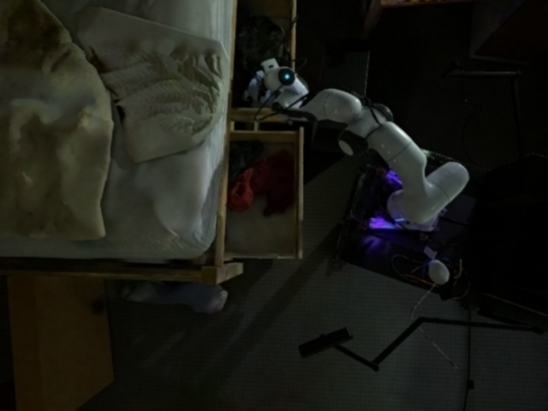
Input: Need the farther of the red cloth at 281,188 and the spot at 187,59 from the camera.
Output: The red cloth at 281,188, by depth.
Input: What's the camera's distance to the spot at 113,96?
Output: Estimated at 1.32 m.
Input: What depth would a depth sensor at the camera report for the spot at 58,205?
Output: Depth: 1.22 m.
